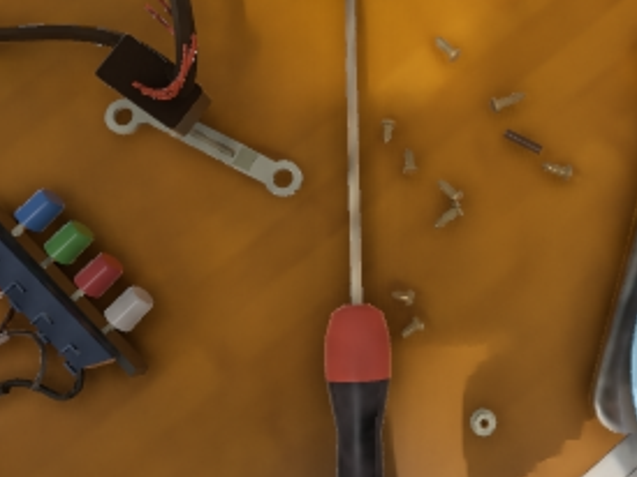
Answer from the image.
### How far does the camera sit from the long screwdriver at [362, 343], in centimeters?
about 21.2 centimeters

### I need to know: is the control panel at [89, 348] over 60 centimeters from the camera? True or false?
false

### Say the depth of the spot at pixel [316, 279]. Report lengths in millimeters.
about 246 millimeters

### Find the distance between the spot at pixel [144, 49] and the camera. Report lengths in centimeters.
about 22.0 centimeters

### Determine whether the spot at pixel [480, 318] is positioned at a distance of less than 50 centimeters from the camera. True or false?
true

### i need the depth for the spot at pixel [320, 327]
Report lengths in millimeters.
about 243 millimeters

